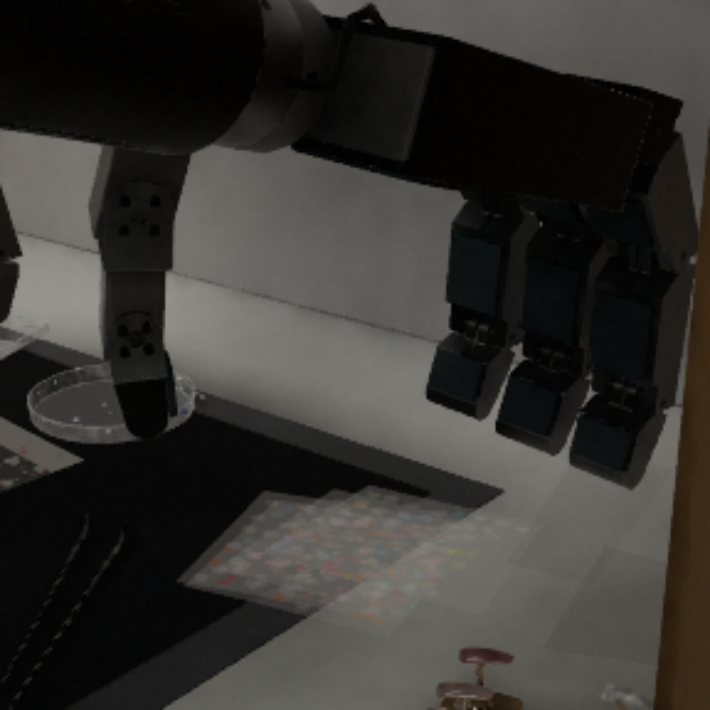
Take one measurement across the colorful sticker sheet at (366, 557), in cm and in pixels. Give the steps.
Real size ≈ 13.3 cm
Edge pixels: (229, 526), (499, 588)
Size in pixels = sqrt((499 - 229)^2 + (588 - 526)^2) = 277 px
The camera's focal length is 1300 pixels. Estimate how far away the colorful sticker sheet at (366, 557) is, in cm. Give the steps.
Depth = focal length * real size / size in pixels = 1300 * 13.3 / 277 = 62.4 cm
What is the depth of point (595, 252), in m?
0.48
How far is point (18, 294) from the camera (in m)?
1.02
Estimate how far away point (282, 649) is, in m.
0.54
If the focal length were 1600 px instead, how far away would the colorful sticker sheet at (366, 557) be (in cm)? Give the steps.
Depth = focal length * real size / size in pixels = 1600 * 13.3 / 277 = 76.8 cm
